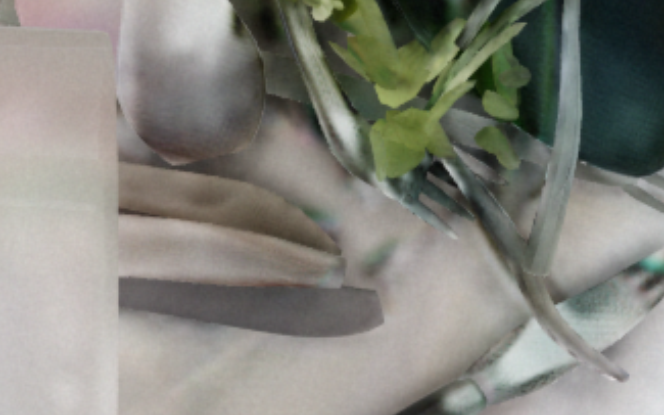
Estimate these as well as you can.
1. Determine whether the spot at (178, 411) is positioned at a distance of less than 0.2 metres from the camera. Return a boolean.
false
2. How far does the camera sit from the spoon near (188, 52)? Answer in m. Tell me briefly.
0.275 metres from the camera.
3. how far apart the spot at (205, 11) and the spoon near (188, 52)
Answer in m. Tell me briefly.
That's roughly 0.010 metres.
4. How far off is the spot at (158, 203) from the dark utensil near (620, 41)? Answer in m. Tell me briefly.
Roughly 0.125 metres in a straight line.
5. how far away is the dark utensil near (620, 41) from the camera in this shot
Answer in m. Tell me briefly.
Approximately 0.303 metres.
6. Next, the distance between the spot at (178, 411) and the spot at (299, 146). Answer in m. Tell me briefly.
They're about 0.077 metres apart.
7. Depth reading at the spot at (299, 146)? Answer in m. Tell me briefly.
Its depth is about 0.297 metres.
